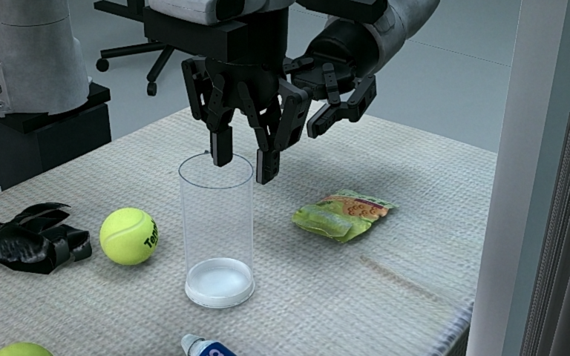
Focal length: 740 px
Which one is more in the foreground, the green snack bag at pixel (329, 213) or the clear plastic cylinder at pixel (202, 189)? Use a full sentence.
Weighing the green snack bag at pixel (329, 213) against the clear plastic cylinder at pixel (202, 189) for camera distance, the nearer is the clear plastic cylinder.
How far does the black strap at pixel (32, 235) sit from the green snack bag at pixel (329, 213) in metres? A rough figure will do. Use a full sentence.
Going straight from the green snack bag at pixel (329, 213) to the black strap at pixel (32, 235) covers 0.35 m.
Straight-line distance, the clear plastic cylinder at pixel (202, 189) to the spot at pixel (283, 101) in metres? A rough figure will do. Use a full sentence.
In the real scene, the clear plastic cylinder at pixel (202, 189) and the spot at pixel (283, 101) are separated by 0.12 m, point to point.
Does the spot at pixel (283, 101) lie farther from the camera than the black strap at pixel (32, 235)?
nope
